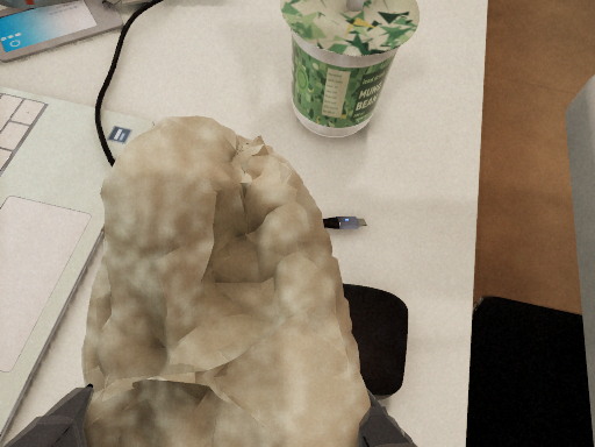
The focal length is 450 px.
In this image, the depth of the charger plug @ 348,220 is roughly 331 millimeters.
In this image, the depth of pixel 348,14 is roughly 303 millimeters.
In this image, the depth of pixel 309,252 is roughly 110 millimeters.
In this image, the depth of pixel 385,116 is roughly 396 millimeters.
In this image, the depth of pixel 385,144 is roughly 380 millimeters.
